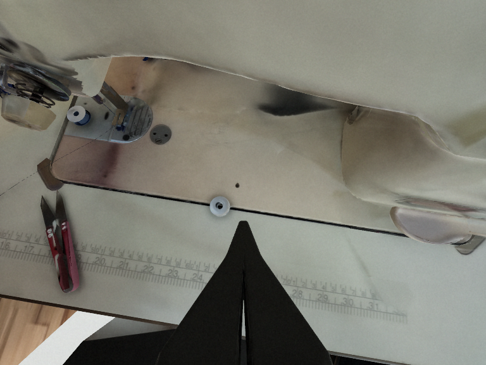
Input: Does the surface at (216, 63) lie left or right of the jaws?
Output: left
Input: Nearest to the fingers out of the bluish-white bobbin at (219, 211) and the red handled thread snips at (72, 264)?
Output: the bluish-white bobbin
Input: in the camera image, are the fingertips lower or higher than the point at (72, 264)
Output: higher
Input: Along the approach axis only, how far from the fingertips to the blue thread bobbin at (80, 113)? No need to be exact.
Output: 15cm
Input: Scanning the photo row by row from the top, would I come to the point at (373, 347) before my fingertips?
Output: no
